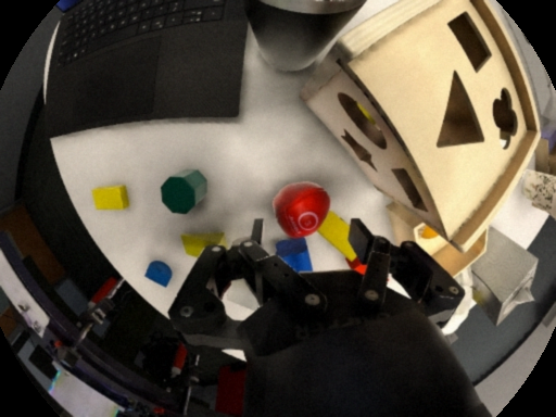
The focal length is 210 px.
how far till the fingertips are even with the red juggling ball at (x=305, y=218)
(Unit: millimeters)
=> 6 mm
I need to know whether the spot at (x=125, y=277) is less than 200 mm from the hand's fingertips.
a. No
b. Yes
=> a. No
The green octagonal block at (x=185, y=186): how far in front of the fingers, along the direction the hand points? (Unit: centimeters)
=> 2.0 cm
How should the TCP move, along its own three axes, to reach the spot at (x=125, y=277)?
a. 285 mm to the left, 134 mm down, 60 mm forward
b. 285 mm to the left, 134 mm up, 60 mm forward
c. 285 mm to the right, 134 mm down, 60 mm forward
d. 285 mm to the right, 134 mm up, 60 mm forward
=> a. 285 mm to the left, 134 mm down, 60 mm forward
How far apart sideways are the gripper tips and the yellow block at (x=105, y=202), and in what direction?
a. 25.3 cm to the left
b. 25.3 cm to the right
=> a. 25.3 cm to the left
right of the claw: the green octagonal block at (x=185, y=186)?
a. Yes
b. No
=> b. No
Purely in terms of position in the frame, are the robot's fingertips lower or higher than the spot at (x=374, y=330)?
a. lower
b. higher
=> b. higher
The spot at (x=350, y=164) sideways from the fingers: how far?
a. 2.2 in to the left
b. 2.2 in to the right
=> b. 2.2 in to the right
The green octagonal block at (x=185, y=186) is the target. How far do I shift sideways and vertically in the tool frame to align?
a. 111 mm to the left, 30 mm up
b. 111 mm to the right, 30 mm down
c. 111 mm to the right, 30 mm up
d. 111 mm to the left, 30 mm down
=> a. 111 mm to the left, 30 mm up
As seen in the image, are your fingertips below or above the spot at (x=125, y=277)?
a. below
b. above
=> b. above
